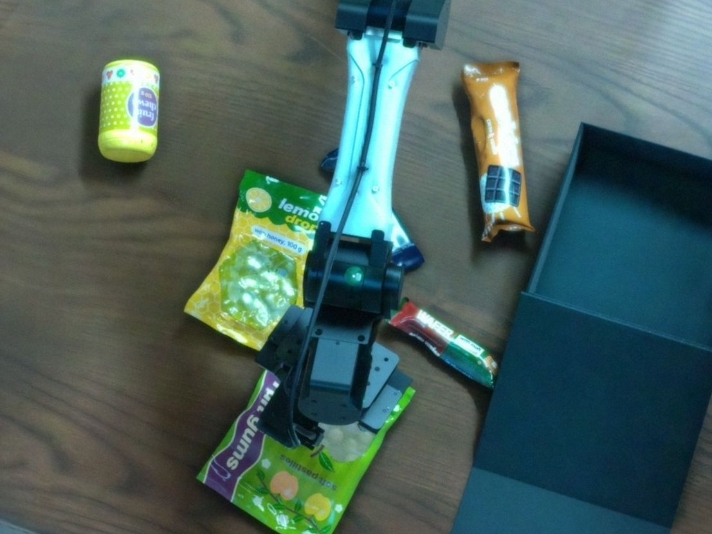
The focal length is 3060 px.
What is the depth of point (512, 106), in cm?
304.1
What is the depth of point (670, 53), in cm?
307.8
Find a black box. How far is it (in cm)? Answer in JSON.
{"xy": [584, 341], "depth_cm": 293.2}
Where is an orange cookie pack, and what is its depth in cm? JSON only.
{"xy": [509, 186], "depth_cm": 300.7}
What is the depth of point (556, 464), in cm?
295.8
